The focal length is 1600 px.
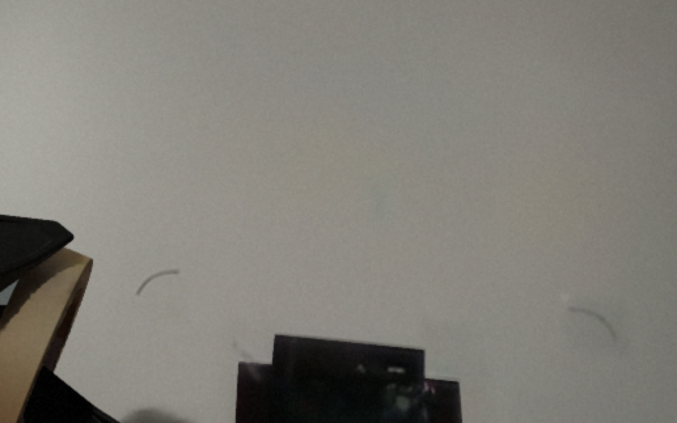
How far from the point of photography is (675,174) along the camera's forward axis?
3.949ft

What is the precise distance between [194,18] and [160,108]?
0.106 meters

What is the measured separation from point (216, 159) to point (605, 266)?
11.34 inches

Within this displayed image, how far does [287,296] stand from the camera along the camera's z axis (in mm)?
1078

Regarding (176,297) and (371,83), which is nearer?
(176,297)

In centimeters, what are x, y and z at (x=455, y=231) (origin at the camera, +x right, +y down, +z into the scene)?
(8.3, 1.4, 113.8)

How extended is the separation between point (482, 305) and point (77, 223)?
0.283m

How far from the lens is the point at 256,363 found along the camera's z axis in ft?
3.402

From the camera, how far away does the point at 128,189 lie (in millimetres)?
1128

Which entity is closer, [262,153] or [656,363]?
[656,363]

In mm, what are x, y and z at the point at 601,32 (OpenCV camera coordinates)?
(215, -146, 1308)

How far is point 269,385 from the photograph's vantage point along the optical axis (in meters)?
1.026

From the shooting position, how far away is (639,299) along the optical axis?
43.88 inches

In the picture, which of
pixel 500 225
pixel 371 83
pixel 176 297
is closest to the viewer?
pixel 176 297

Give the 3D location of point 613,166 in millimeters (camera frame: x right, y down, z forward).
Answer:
(206, -33, 1202)

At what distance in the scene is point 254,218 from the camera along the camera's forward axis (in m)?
1.123

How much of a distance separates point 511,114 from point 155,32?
28.3 centimetres

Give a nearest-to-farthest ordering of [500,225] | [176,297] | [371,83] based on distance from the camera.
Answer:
[176,297]
[500,225]
[371,83]

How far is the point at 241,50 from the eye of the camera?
4.072ft

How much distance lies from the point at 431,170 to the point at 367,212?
0.067m

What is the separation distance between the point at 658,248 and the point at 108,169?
397mm

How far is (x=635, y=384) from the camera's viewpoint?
41.85 inches

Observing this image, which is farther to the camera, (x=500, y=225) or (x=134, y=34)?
(x=134, y=34)
